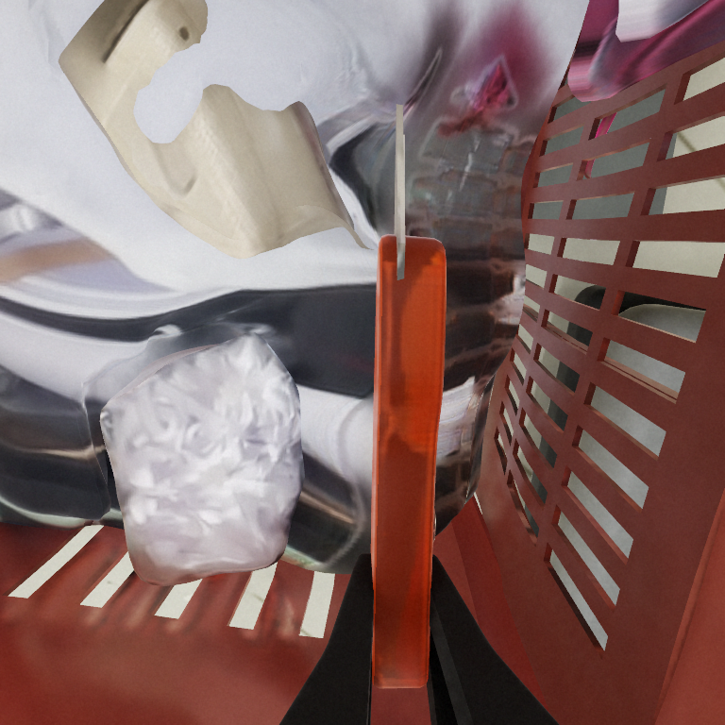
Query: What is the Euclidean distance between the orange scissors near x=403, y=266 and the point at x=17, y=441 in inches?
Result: 10.1
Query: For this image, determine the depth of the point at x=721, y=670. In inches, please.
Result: 5.1
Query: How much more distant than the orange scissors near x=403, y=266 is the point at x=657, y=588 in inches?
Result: 2.7
